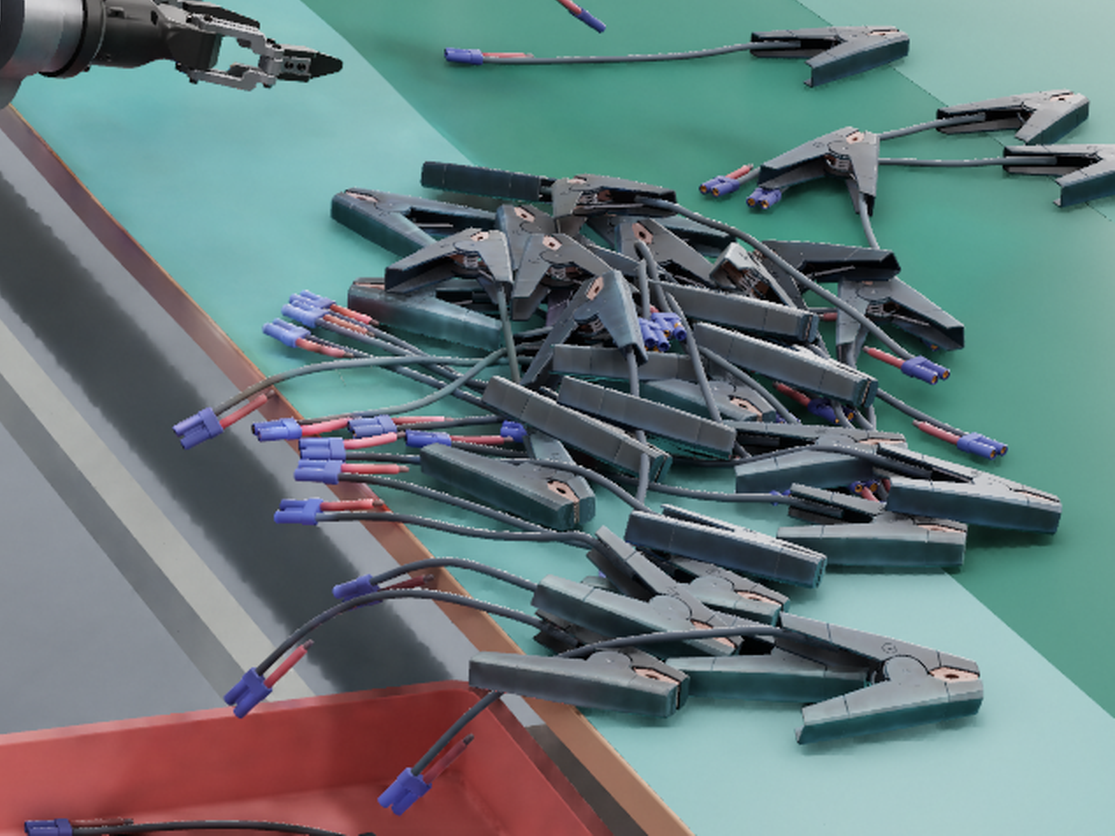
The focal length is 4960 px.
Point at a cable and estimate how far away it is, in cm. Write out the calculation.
Pixel: (64, 824)
Edge pixels: (25, 827), (305, 827)
Apparent span = 305 − 25 = 280 px
Real span ≈ 17.9 cm
Distance = focal length × real span / apparent span = 4960 × 17.9 / 280 = 317.1 cm
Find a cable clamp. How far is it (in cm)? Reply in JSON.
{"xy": [787, 169], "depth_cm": 365.3}
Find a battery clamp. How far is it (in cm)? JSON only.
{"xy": [838, 44], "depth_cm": 395.3}
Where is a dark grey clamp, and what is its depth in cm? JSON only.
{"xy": [553, 267], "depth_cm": 335.7}
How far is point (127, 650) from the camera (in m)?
4.583
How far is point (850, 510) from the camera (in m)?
3.095
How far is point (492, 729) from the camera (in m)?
3.214
